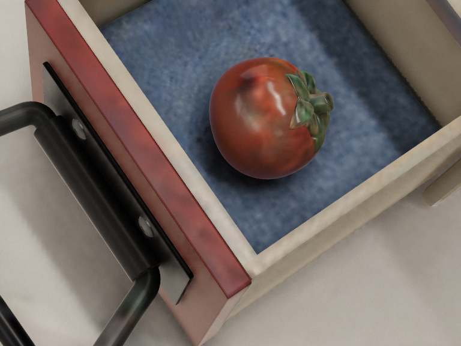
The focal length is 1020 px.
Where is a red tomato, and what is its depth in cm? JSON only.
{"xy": [267, 103], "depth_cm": 33.1}
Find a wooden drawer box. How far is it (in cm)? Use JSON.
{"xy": [452, 174], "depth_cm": 38.5}
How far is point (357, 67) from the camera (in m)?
0.383
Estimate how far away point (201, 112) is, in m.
0.366
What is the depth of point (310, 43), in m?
0.383
